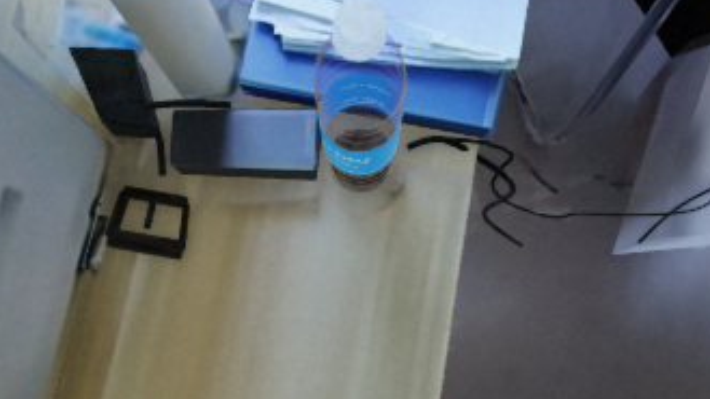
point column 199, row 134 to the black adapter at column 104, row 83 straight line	11 cm.
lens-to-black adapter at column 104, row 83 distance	48 cm.
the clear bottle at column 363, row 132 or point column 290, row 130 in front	The clear bottle at column 363, row 132.
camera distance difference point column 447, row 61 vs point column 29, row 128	11 cm.
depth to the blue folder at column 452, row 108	48 cm.
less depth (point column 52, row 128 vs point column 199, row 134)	Point column 52, row 128.
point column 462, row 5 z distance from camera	48 cm.
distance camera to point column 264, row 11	48 cm.
